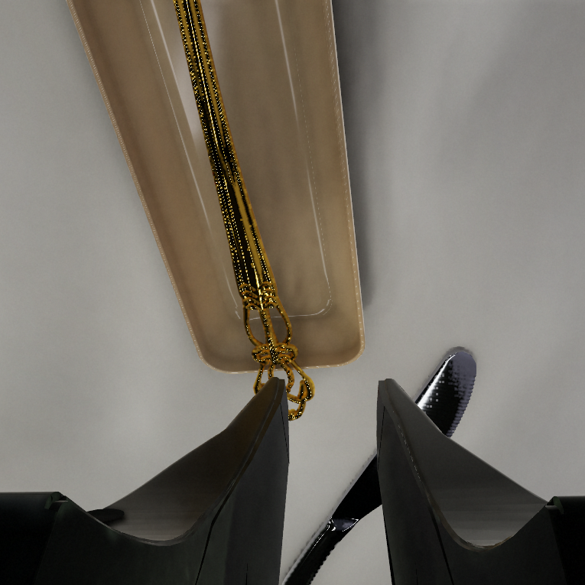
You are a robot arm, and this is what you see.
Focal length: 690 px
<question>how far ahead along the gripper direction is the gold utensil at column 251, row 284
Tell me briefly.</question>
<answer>1.5 inches from the fingertips.</answer>
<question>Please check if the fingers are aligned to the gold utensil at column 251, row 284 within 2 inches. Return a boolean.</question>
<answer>True</answer>
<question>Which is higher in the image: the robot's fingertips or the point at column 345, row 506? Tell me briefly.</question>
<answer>In the image, the robot's fingertips appear higher than the point at column 345, row 506.</answer>
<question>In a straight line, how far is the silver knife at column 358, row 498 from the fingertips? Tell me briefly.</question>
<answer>Roughly 6.6 inches.</answer>
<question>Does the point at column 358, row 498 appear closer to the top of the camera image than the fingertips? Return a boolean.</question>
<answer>False.</answer>
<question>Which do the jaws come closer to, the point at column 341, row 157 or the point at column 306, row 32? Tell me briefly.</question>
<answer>It's the point at column 341, row 157 that's closer.</answer>
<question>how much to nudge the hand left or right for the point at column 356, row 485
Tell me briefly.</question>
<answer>Around 0.4 inches to the right.</answer>
